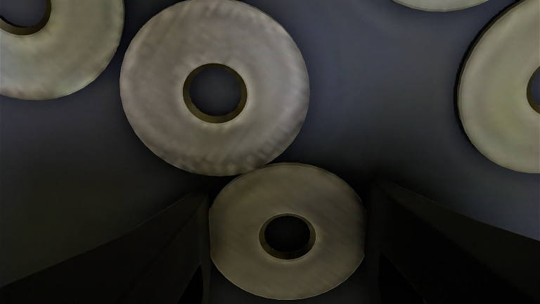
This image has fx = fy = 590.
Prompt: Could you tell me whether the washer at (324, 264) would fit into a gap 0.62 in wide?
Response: no

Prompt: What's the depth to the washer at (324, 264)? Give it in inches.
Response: about 4.4 in

